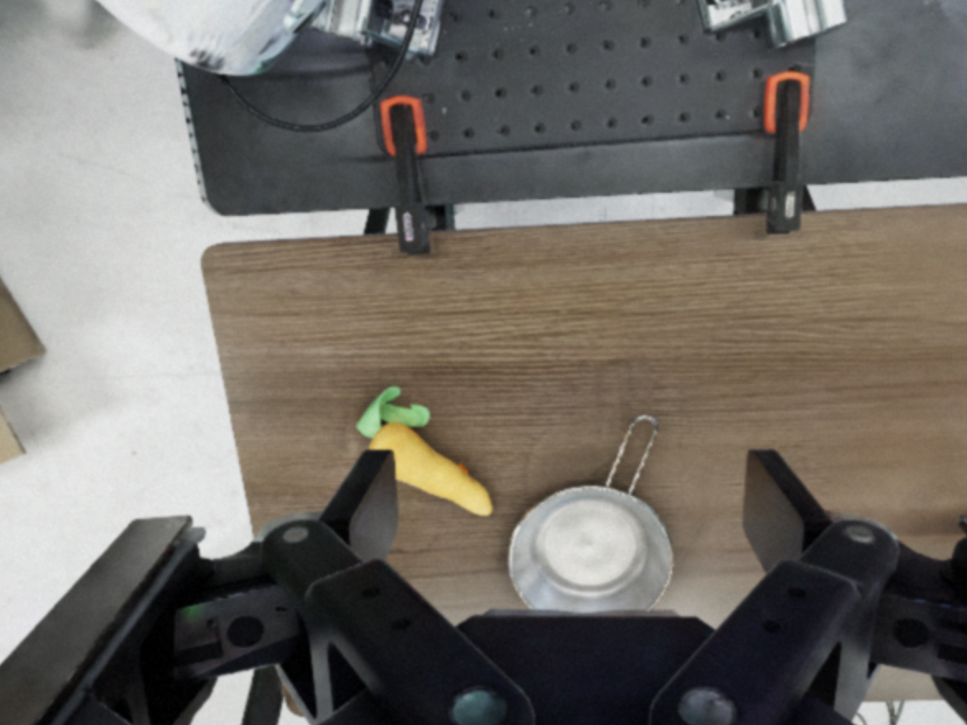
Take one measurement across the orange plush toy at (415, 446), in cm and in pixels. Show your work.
Physical size ≈ 12.8 cm
Edge pixels: (373, 402), (479, 515)
Size in pixels = sqrt((479 - 373)^2 + (515 - 402)^2) = 155 px
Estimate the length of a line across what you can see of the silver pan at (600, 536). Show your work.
Physical size ≈ 11.3 cm
Edge pixels: (516, 527), (653, 510)
Size in pixels = sqrt((653 - 516)^2 + (527 - 510)^2) = 138 px
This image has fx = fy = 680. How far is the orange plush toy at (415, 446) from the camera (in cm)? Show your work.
Depth = focal length * physical size / size in pixels = 680 * 12.8 / 155 = 56.2 cm
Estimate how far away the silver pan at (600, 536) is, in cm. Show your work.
Depth = focal length * physical size / size in pixels = 680 * 11.3 / 138 = 55.7 cm
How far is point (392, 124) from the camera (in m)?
0.475
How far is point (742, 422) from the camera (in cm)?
55.7
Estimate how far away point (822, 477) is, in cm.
56.8
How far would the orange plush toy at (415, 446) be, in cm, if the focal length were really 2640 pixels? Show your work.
Depth = focal length * physical size / size in pixels = 2640 * 12.8 / 155 = 218.0 cm
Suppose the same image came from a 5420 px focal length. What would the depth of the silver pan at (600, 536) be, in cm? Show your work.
Depth = focal length * physical size / size in pixels = 5420 * 11.3 / 138 = 443.8 cm
